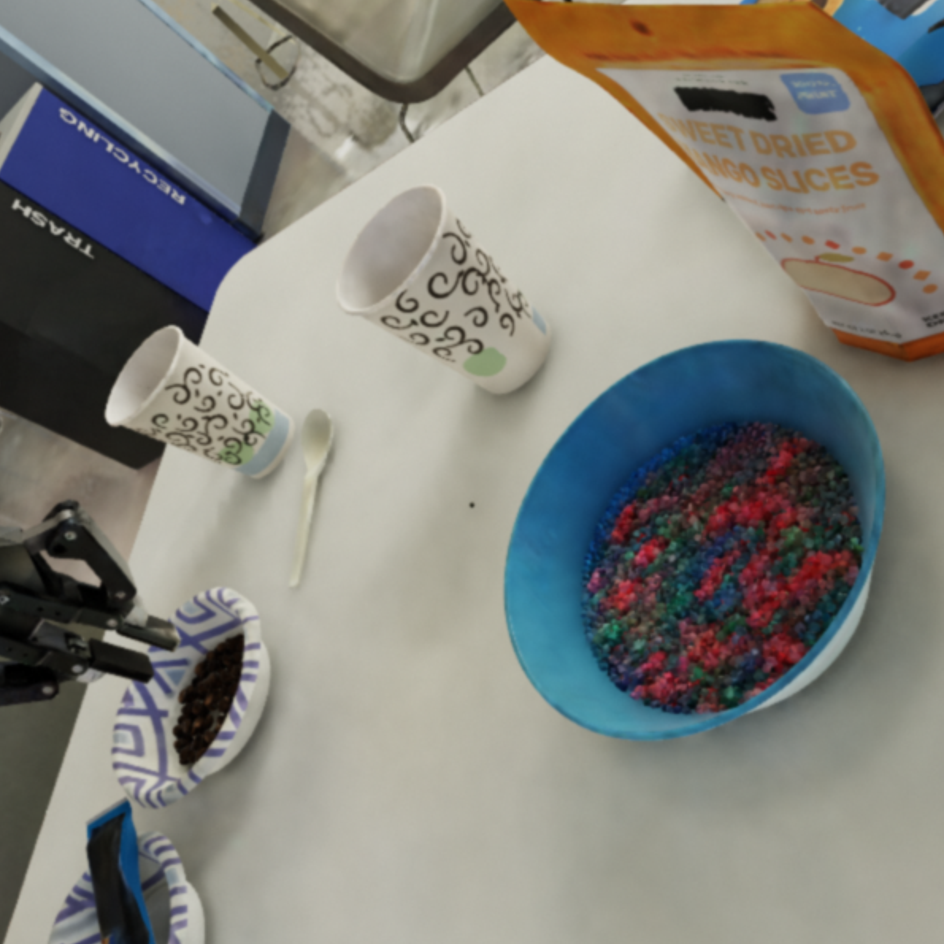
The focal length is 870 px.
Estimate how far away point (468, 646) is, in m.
0.488
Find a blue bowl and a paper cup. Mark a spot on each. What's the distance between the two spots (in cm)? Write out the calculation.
Blue bowl: pixel (594, 476), depth ≈ 42.3 cm
Paper cup: pixel (430, 299), depth ≈ 48.2 cm
Offset in the image plane ≈ 13.6 cm
Depth offset = 48.2 − 42.3 = 5.9 cm
Total distance = √(offset in the image plane² + depth offset²) = √(13.6² + 5.9²) = 14.8 cm
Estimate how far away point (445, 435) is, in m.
0.587
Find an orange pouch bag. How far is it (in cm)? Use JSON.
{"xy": [717, 88], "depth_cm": 29.5}
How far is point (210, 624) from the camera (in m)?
0.626
